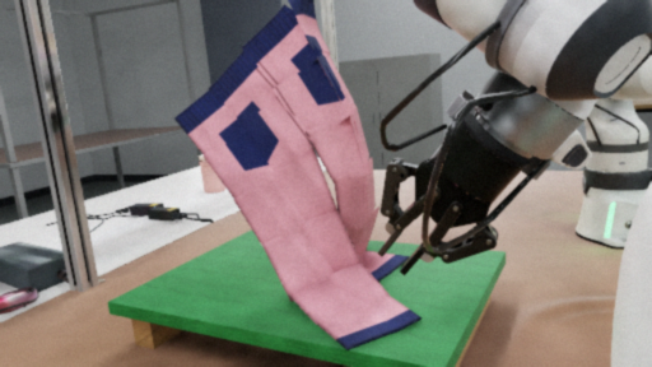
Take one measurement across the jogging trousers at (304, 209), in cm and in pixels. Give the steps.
Real size ≈ 42.9 cm
Endpoints: (241, 52), (359, 345)
Size in the image = √((359 - 241)² + (345 - 52)²) = 316 px
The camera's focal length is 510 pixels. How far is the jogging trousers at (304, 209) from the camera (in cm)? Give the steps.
Depth = focal length × real size / size in the image = 510 × 42.9 / 316 = 69.2 cm
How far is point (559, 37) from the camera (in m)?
0.327
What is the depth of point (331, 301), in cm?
68.7
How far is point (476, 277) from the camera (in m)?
0.746
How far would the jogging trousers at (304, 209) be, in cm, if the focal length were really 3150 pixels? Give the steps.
Depth = focal length × real size / size in the image = 3150 × 42.9 / 316 = 427.6 cm
